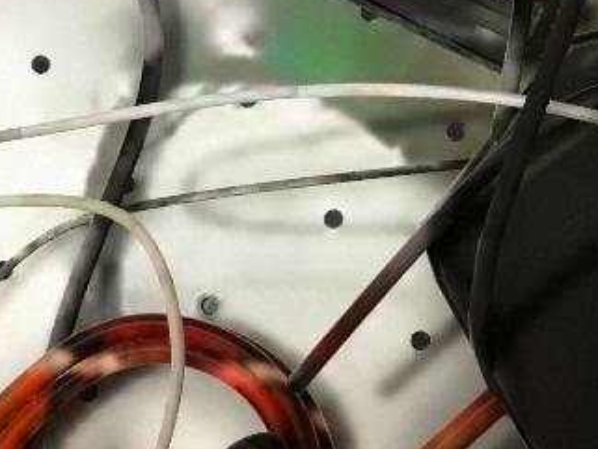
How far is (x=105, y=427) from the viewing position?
128.7 centimetres

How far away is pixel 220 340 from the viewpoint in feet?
4.171

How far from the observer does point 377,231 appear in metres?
1.287

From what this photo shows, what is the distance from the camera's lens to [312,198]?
129.0 centimetres

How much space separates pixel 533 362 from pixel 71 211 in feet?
0.446

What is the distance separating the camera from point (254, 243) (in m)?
1.290

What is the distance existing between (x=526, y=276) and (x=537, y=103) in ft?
0.284

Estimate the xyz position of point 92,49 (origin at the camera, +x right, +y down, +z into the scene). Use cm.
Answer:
(-5.6, -4.7, 130.0)

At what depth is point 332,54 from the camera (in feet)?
4.246

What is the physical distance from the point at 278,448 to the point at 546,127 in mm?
109

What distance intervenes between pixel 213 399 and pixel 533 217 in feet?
0.335

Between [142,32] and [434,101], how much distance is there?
8.0 centimetres

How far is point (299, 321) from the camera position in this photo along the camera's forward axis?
1.286m

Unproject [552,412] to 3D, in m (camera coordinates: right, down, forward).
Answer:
(0.065, 0.048, 1.245)

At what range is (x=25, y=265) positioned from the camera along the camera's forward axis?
50.95 inches

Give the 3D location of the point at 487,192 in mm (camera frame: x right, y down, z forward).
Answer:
(49, -8, 1254)

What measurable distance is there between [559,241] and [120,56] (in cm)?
13.4

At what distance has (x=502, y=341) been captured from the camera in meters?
1.249
